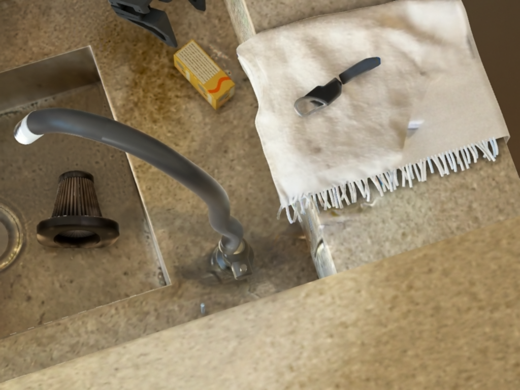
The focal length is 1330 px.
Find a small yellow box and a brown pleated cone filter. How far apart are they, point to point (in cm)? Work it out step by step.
Small yellow box: pixel (198, 75), depth ≈ 160.8 cm
Brown pleated cone filter: pixel (78, 211), depth ≈ 168.1 cm
Gap in the image plane ≈ 22.7 cm
Depth gap = 168.1 - 160.8 = 7.3 cm
Straight-line distance = √(gap in the image plane² + depth gap²) = √(22.7² + 7.3²) = 23.8 cm
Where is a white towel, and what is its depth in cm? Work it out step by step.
Location: (417, 38)
Opposite edges: (258, 133), (482, 65)
Apparent span = √((482 - 258)² + (133 - 65)²) = 234 px
Actual span ≈ 26.8 cm
Depth = focal length × actual span / apparent span = 1330 × 26.8 / 234 = 152.3 cm
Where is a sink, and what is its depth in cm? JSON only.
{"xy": [57, 77], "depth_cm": 172.3}
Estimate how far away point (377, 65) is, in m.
1.500
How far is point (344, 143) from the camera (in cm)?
147.5
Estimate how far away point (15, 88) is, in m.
1.712
